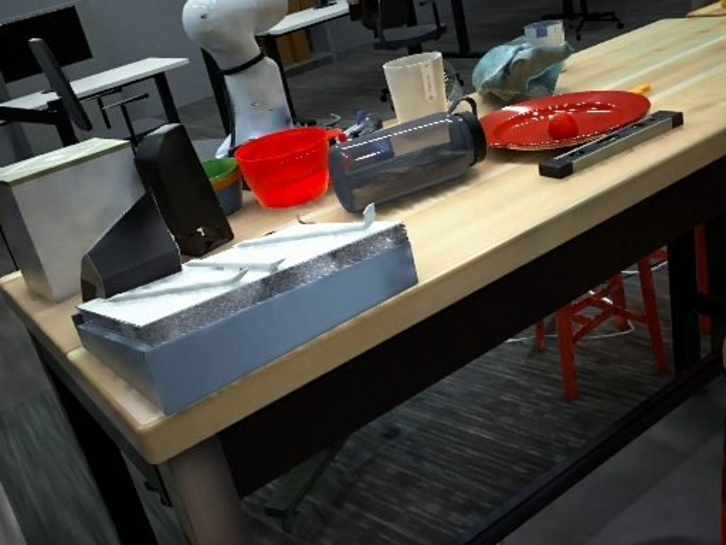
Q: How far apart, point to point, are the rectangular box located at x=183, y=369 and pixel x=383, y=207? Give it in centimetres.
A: 44.5 centimeters
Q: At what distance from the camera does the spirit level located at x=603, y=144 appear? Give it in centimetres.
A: 103.6 centimeters
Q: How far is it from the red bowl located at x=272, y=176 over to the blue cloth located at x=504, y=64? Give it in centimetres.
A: 49.5 centimeters
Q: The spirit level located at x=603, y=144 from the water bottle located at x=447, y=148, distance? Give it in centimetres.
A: 20.1 centimeters
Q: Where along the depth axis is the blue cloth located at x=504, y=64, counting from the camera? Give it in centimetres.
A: 136.2 centimeters
